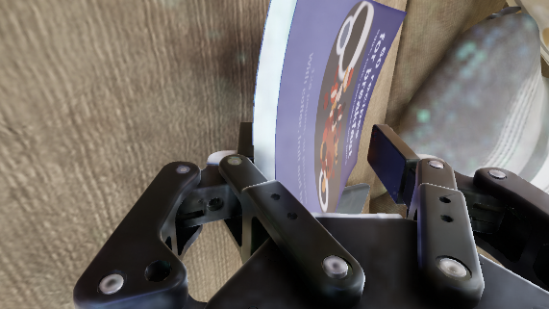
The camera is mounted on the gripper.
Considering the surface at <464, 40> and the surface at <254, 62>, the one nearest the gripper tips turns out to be the surface at <254, 62>.
